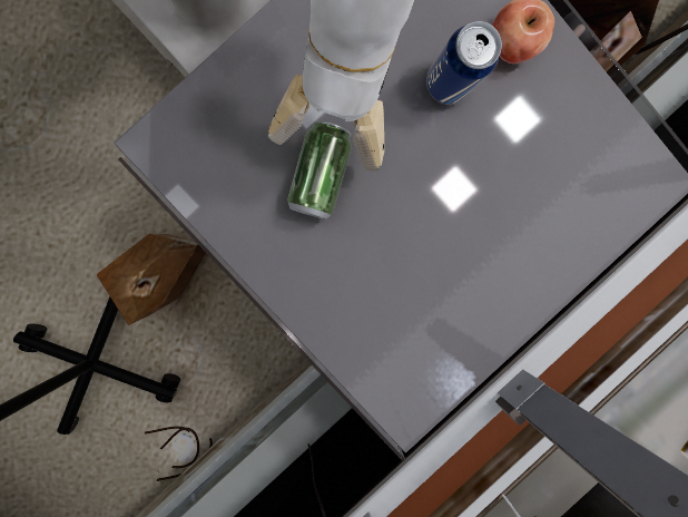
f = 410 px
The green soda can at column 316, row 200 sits 21 inches from the camera.
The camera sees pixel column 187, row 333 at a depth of 57 inches.
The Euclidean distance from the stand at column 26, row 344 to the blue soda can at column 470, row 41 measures 62 inches.
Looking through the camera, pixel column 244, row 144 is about 23 inches away.
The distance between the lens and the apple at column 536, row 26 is 21 inches.
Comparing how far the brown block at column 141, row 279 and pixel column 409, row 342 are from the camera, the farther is the brown block at column 141, row 279.
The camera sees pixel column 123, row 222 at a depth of 55 inches.
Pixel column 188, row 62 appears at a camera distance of 44 inches.
